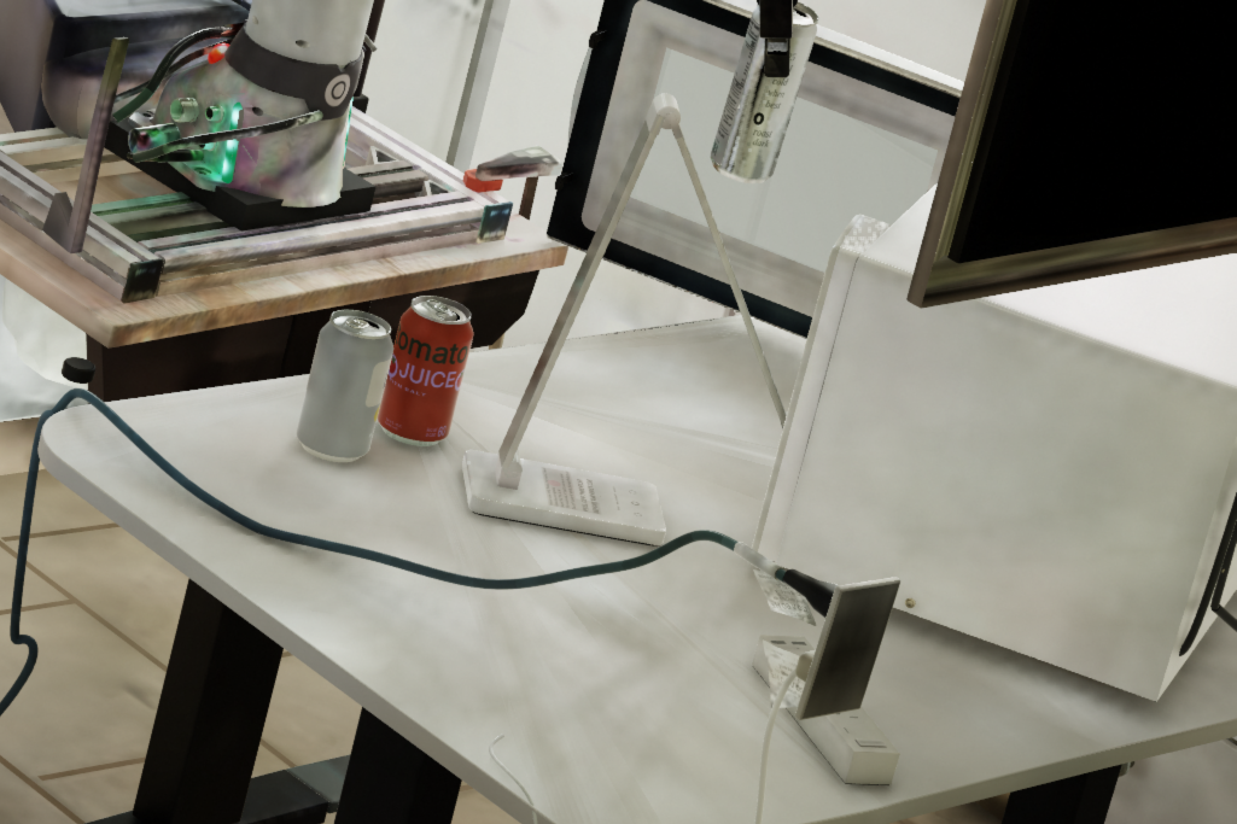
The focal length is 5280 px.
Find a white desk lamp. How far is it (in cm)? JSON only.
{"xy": [570, 504], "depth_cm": 458.2}
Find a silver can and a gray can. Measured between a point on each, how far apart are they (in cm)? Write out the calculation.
Silver can: pixel (753, 127), depth ≈ 452.4 cm
Gray can: pixel (354, 402), depth ≈ 456.1 cm
Offset across the image ≈ 41.6 cm
Depth offset = 456.1 - 452.4 = 3.7 cm
Distance = √(offset across the image² + depth offset²) = √(41.6² + 3.7²) = 41.8 cm
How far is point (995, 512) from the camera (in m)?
4.474
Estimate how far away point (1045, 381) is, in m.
4.422
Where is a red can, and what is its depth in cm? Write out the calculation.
Position in the image: (447, 339)
Edge pixels: (407, 443), (444, 298)
Apparent size = √((444 - 407)² + (443 - 298)²) = 150 px
Actual size ≈ 13.3 cm
Depth = focal length × actual size / apparent size = 5280 × 13.3 / 150 = 468.2 cm
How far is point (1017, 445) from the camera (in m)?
4.448
